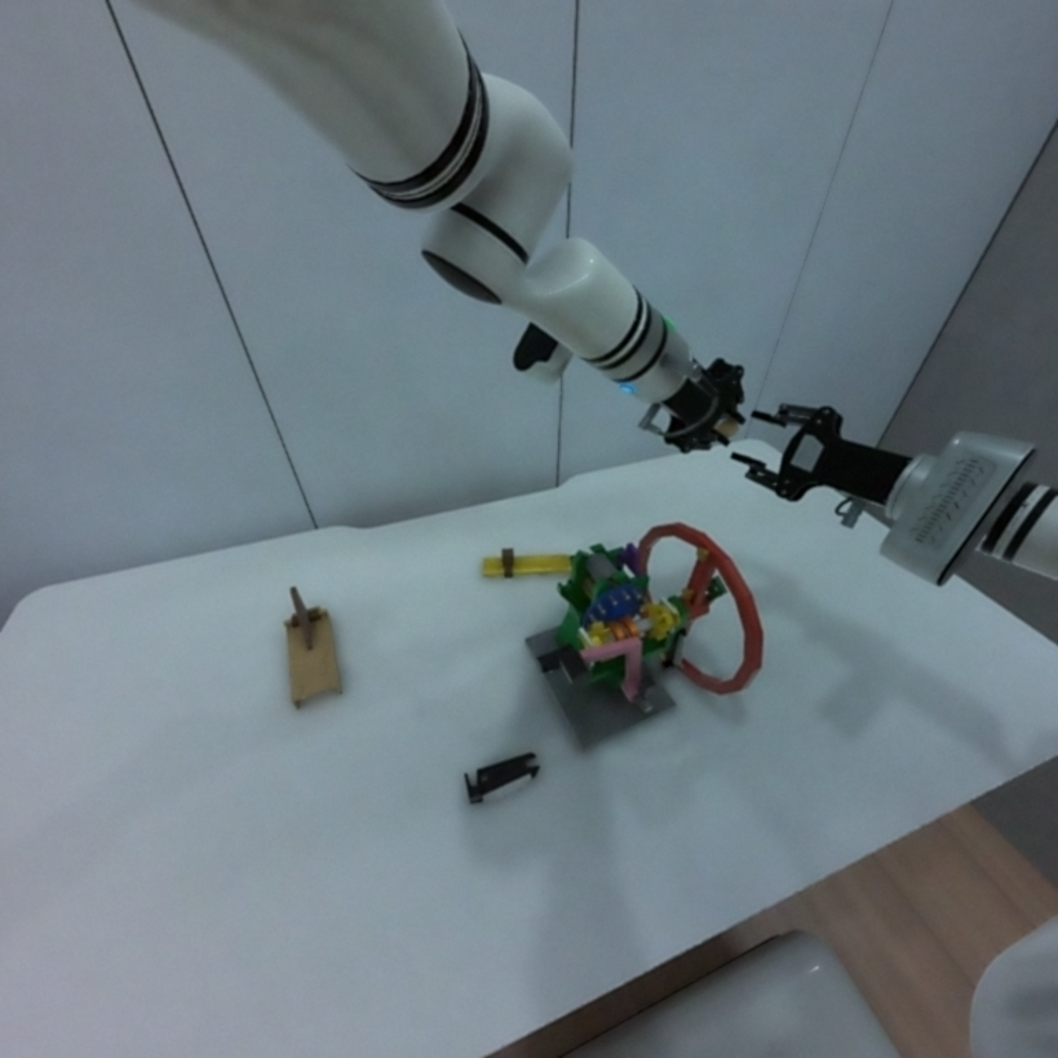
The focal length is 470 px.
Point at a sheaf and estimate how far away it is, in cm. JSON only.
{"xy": [562, 562], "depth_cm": 64.8}
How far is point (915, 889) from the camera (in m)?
0.977
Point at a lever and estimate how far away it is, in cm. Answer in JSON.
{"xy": [579, 670], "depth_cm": 38.1}
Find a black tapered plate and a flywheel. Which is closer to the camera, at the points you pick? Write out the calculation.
Black tapered plate: pixel (506, 780), depth ≈ 43.9 cm
Flywheel: pixel (732, 579), depth ≈ 39.7 cm
Compare the depths: 39.7 < 43.9
Answer: flywheel
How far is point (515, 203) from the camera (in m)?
0.229
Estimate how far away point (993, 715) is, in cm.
49.1
